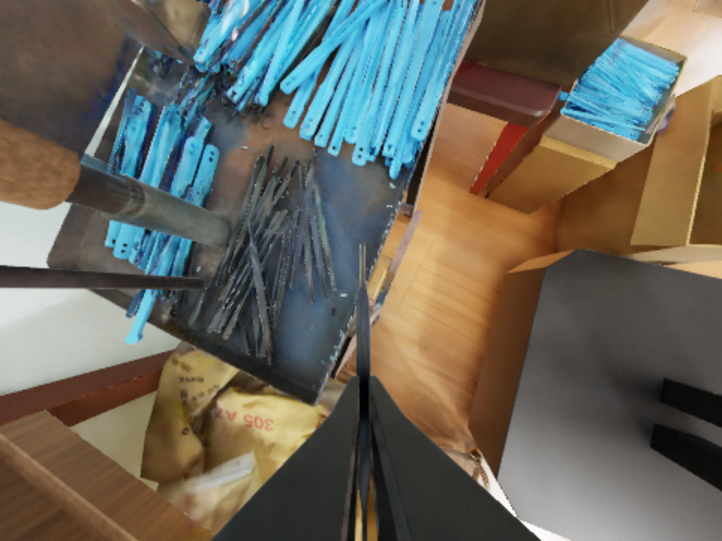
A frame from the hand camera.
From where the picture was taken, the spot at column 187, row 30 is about 10.0 centimeters away.
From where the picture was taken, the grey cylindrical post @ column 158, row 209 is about 14.5 centimeters away.
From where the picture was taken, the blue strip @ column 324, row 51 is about 20.3 centimeters away.
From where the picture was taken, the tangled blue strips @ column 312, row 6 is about 20.5 centimeters away.
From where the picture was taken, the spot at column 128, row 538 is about 21.0 centimeters away.
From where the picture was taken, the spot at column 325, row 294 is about 19.8 centimeters away.
